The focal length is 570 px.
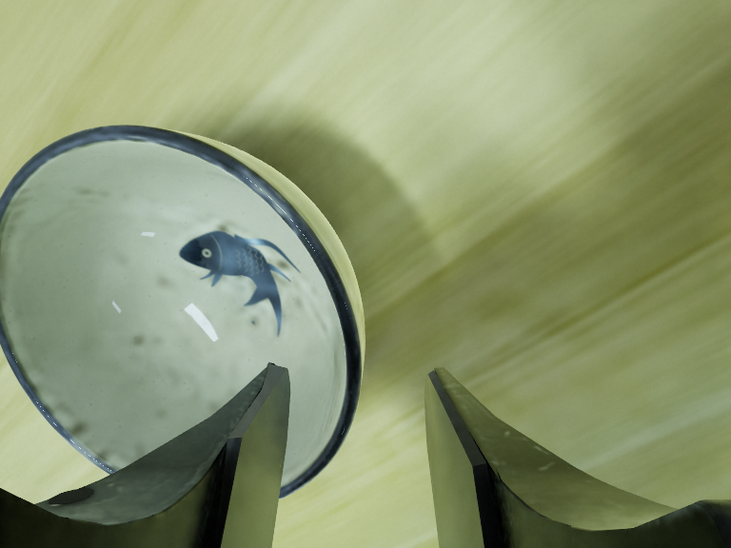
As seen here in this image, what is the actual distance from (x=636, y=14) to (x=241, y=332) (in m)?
0.157

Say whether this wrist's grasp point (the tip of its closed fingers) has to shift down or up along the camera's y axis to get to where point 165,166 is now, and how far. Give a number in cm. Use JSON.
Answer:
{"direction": "up", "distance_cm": 5.4}

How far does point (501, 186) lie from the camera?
177 mm

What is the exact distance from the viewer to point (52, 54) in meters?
0.204

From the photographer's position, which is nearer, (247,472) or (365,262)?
(247,472)

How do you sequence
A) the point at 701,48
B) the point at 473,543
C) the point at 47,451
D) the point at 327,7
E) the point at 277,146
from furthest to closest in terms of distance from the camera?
the point at 47,451 → the point at 277,146 → the point at 327,7 → the point at 701,48 → the point at 473,543

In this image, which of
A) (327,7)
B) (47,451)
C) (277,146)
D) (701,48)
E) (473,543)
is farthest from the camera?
(47,451)

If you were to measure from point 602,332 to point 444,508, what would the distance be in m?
0.094

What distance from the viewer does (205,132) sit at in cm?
19.8

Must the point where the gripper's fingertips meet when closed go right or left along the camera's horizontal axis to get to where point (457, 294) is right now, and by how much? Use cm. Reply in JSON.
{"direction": "right", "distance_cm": 3.4}

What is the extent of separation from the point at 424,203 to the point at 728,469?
0.438 ft

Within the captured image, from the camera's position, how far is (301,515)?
0.826 feet

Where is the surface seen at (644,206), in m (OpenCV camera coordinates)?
(0.082, -0.020, 0.168)

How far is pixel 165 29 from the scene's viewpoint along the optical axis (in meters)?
0.189

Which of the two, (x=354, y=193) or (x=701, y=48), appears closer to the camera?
(x=701, y=48)

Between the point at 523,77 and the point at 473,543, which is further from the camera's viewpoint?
the point at 523,77

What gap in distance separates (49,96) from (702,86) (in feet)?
0.702

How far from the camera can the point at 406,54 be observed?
0.171 m

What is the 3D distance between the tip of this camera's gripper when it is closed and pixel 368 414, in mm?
86

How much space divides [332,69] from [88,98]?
0.306 feet

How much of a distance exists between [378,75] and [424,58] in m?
0.015

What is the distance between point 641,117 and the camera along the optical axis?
0.160 meters

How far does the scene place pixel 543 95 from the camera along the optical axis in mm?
165

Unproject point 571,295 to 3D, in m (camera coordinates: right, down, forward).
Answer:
(0.066, 0.007, 0.183)

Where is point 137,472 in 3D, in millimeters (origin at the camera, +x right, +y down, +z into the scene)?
(-33, 28, 82)

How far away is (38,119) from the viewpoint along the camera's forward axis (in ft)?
0.706

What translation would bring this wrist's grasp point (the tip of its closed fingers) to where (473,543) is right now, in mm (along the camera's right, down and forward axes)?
(19, 19, -54)
